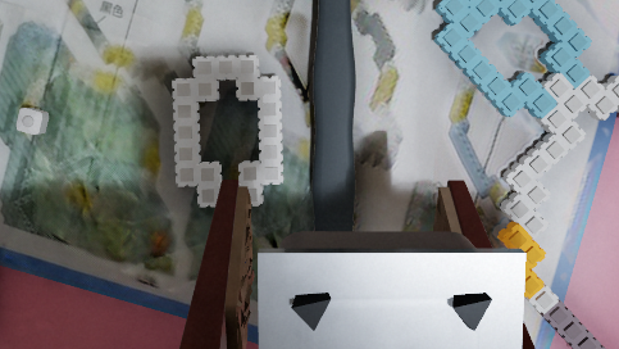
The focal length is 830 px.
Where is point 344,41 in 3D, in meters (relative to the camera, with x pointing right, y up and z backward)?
(0.009, 0.034, -0.215)

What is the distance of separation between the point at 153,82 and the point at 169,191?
0.030m

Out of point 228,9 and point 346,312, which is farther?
point 228,9

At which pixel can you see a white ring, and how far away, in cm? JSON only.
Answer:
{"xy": [204, 68], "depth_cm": 21.7}

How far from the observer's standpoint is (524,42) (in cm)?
22.3

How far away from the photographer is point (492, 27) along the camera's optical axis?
22.3 cm

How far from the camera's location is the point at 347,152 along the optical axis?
0.717 feet

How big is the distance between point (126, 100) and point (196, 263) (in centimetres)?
4.9

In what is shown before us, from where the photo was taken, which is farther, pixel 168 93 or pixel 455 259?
pixel 168 93

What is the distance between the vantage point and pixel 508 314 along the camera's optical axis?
8.4cm

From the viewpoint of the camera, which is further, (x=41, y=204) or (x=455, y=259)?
(x=41, y=204)

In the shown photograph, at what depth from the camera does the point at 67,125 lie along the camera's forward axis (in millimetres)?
226

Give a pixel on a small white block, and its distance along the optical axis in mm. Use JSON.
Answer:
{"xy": [39, 121], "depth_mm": 219}

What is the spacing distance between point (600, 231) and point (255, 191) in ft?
0.315

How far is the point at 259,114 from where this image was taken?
0.220m

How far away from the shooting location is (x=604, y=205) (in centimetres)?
22.9

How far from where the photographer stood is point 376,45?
0.223 meters

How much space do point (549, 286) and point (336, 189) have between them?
2.59 inches

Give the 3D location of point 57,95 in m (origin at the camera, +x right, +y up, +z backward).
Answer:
(-0.069, 0.022, -0.226)
